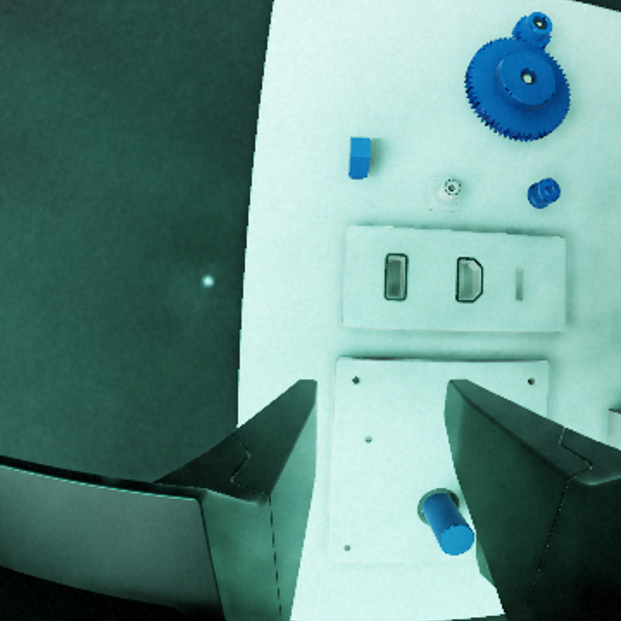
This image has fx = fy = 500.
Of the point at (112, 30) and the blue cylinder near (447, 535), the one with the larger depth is the point at (112, 30).
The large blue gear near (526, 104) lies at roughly twenty-two centimetres from the camera.
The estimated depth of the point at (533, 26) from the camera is twenty-two centimetres.
